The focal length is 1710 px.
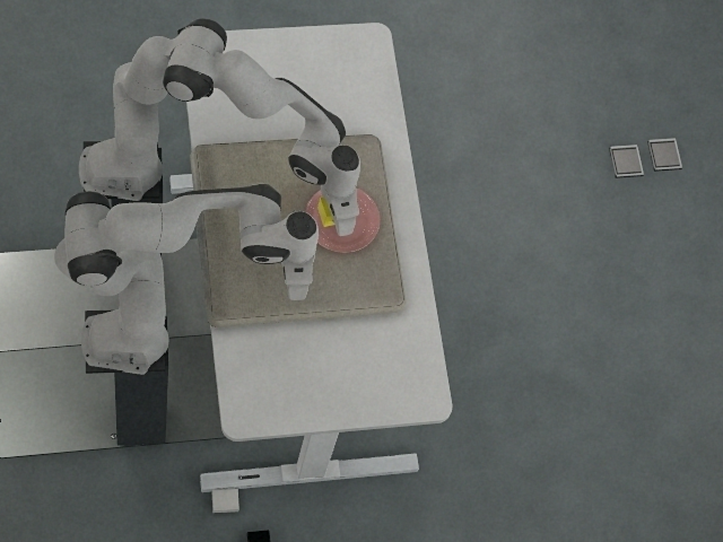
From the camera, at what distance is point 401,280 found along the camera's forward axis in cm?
449.7

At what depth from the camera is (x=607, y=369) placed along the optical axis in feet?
17.385

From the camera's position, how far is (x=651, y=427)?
5238mm

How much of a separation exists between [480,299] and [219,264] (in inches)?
46.03

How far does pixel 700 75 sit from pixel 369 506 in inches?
75.38

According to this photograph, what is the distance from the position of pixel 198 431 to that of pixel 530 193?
1.342 metres

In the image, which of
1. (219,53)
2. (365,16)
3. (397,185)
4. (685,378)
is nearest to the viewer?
(219,53)

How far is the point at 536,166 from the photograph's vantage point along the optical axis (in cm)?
556.5

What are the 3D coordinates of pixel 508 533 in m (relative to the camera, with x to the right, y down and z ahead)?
(0.435, 0.775, 5.046)

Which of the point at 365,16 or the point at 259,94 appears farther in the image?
the point at 365,16

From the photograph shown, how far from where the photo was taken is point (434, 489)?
507.5cm

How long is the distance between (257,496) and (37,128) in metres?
1.383

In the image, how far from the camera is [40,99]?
17.885 ft

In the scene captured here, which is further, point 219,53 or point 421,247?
point 421,247

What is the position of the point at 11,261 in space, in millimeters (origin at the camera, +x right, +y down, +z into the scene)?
(-1063, -29, 5203)

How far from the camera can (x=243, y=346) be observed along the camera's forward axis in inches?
173.90

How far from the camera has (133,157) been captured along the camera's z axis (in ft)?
14.668
